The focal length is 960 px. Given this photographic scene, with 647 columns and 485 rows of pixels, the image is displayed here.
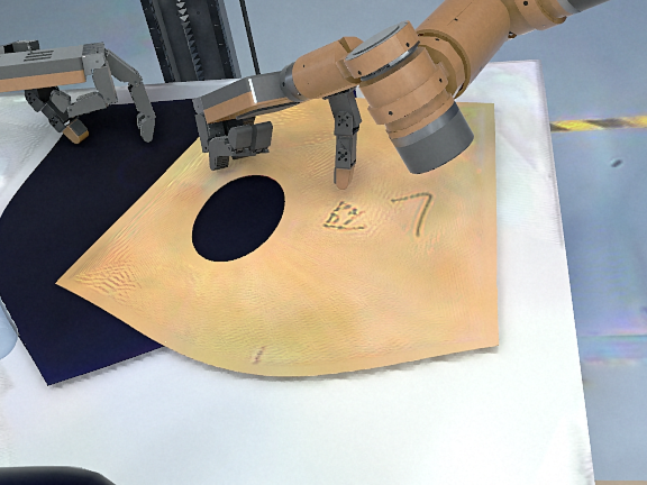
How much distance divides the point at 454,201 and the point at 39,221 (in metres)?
0.560

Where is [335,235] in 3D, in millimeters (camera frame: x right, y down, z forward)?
(15, -9, 1204)

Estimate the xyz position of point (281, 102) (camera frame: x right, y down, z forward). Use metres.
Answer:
(-0.049, -0.163, 1.120)

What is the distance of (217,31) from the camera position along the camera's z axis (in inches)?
68.05

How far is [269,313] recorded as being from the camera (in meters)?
1.122

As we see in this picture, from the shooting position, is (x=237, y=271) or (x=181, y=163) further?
(x=181, y=163)

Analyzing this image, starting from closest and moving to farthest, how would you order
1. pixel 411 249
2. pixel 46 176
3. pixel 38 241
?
pixel 411 249 → pixel 38 241 → pixel 46 176

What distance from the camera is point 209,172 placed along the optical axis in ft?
4.373

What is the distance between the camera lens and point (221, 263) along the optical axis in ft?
3.923

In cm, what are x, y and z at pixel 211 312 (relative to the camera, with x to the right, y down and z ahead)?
(-13.2, 8.3, 113.6)

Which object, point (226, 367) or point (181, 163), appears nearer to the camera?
point (226, 367)

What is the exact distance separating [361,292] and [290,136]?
33.3cm

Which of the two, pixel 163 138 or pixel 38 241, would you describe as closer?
pixel 38 241

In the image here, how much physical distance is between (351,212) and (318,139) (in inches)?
6.59

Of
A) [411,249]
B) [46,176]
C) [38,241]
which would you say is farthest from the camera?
[46,176]

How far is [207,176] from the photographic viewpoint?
1326 millimetres

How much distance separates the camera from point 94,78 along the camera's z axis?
128.3 cm

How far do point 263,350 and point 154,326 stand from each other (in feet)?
0.470

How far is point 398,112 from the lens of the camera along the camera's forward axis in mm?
950

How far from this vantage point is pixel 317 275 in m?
1.157

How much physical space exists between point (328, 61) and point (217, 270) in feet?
1.055

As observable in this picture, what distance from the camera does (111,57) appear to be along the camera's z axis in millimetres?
1335

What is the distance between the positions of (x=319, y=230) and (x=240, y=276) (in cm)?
11.9
